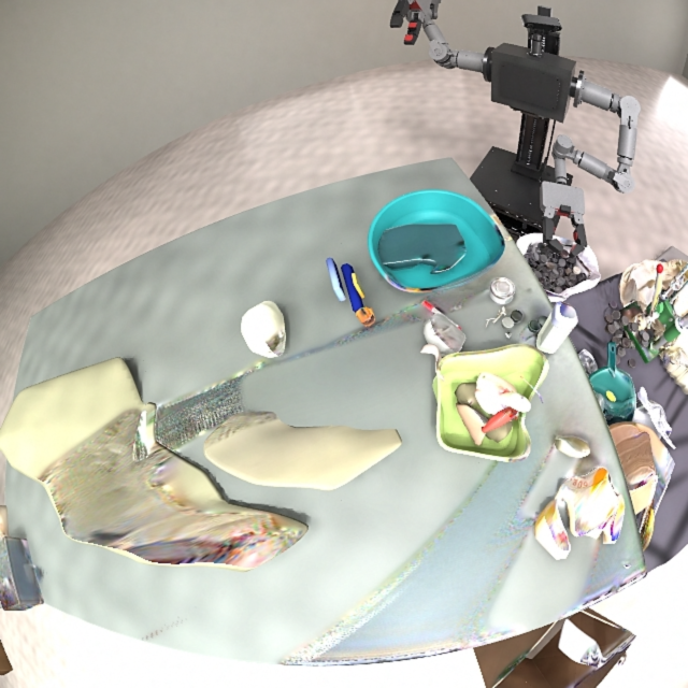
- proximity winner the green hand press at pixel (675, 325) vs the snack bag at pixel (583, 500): The snack bag
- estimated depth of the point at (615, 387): 819 millimetres
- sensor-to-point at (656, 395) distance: 813 millimetres
